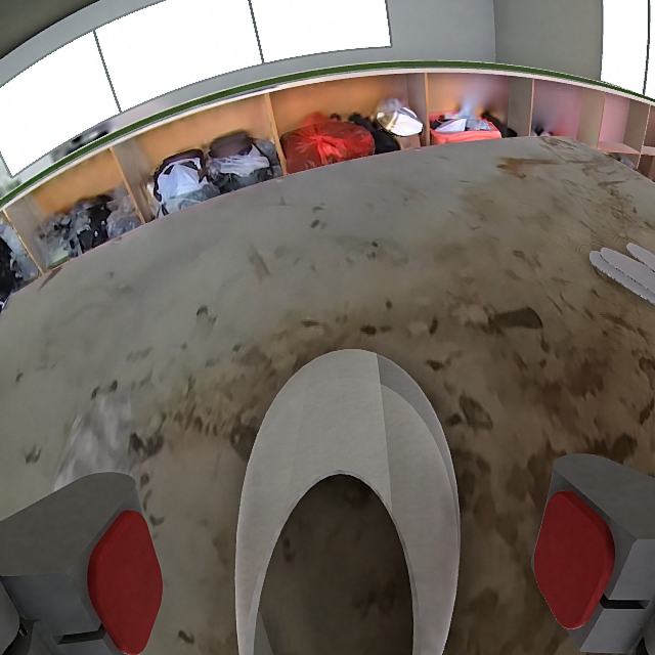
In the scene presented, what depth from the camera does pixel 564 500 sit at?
5.7 cm

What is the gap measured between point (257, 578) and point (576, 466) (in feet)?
0.281

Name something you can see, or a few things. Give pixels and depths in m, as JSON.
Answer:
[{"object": "pale flat strip", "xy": [619, 260], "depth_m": 0.172}]

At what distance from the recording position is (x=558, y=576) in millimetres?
51

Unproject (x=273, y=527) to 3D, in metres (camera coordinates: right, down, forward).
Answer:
(-0.014, 0.052, 0.075)

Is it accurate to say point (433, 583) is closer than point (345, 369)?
Yes

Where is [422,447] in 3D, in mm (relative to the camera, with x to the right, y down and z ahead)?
(29, 37, 97)

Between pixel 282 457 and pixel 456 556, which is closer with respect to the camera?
pixel 456 556

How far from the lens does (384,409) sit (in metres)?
0.110

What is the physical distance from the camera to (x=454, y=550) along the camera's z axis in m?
0.074

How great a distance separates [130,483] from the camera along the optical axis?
69 mm

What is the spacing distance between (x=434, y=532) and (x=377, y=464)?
0.026m

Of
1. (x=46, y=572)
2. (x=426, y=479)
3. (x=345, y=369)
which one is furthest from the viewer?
(x=345, y=369)

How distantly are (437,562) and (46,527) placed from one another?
0.288 ft

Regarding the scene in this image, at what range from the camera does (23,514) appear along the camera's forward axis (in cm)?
4.3

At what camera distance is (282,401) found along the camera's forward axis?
0.417ft

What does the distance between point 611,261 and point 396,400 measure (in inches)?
7.68

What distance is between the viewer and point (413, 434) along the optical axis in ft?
0.333
